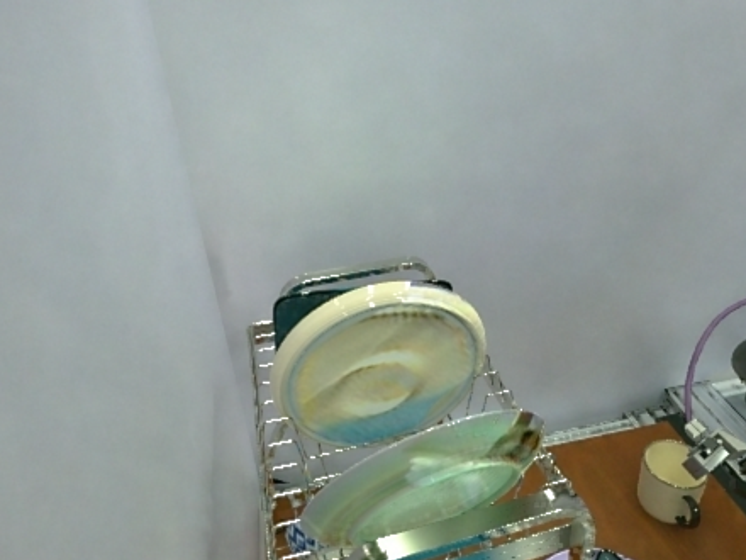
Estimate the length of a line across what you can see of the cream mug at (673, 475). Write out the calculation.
True size: about 11.7 cm
Endpoints: (665, 522), (679, 443)
Apparent size = sqrt((679 - 665)^2 + (522 - 443)^2) = 80 px
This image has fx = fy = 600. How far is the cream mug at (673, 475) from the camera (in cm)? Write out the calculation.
Distance from the camera = focal length * true size / apparent size = 600 * 11.7 / 80 = 87.8 cm
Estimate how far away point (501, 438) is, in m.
0.408
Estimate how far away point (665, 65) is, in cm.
81.9
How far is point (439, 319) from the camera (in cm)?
54.2
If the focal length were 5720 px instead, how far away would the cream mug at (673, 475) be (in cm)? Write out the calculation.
Distance from the camera = focal length * true size / apparent size = 5720 * 11.7 / 80 = 836.5 cm
